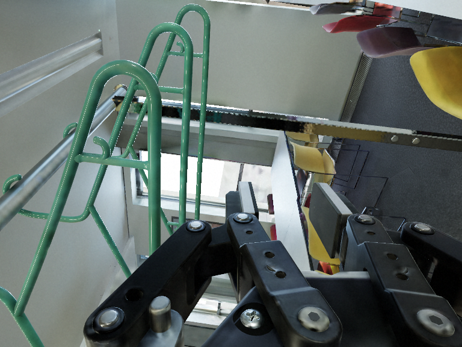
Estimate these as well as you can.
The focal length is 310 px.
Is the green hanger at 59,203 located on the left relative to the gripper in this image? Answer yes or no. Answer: Yes
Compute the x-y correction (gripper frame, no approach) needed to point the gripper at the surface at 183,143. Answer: 6.9 cm left / 2.0 cm down
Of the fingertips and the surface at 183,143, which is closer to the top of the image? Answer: The surface at 183,143
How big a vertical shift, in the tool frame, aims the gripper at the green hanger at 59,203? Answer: 2.7 cm down
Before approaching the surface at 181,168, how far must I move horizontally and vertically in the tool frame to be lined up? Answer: 7.3 cm left / 5.0 cm down
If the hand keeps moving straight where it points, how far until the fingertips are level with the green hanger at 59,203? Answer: 4.4 cm
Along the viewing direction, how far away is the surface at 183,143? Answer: 33.8 cm
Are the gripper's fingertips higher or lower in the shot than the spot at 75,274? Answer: Higher
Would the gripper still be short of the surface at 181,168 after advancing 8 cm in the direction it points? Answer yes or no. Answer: Yes
